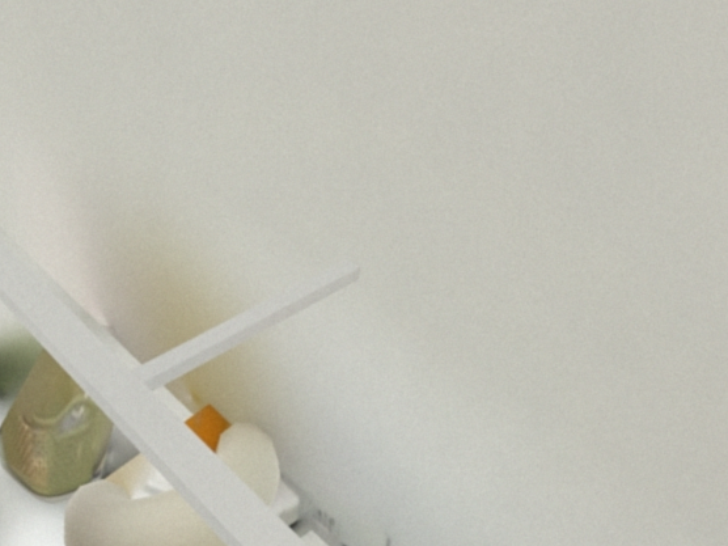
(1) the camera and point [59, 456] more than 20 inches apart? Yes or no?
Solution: Yes
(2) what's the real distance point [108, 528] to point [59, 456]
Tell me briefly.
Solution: My estimate is 17 inches.
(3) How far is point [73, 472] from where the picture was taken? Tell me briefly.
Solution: About 44 inches from the camera.
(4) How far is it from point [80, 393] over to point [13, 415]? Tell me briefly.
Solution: Estimated: 4 inches.
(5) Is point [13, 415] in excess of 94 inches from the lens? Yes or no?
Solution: No
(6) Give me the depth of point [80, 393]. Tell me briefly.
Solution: It's about 48 inches away.
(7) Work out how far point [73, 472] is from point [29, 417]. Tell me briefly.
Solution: About 5 inches, straight-line.
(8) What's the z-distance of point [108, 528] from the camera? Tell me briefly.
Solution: Looks like 30 inches.
